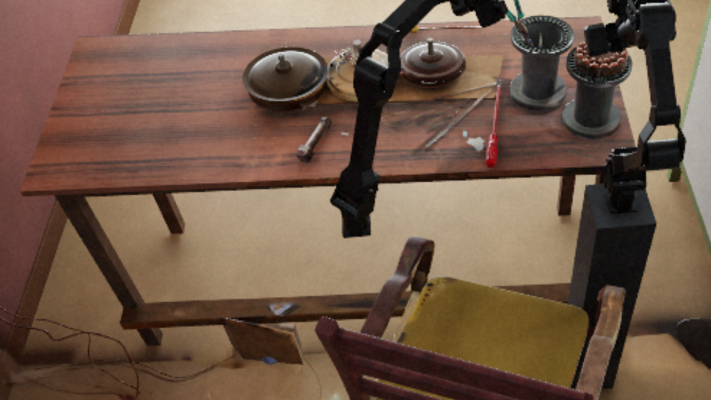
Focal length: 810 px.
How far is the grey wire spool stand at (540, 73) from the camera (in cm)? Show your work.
Actual span ≈ 23.6 cm
Endpoints: (540, 110), (542, 14)
Span in the image = √((542 - 540)² + (110 - 14)²) = 96 px
Depth = focal length · actual span / span in the image = 810 · 23.6 / 96 = 199.1 cm
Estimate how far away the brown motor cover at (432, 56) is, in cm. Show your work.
Actual span ≈ 12.5 cm
Endpoints: (432, 38), (432, 86)
Span in the image = 86 - 38 = 48 px
Depth = focal length · actual span / span in the image = 810 · 12.5 / 48 = 210.9 cm
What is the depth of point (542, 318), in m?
2.04
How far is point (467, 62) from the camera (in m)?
2.19
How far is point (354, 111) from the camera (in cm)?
209.1
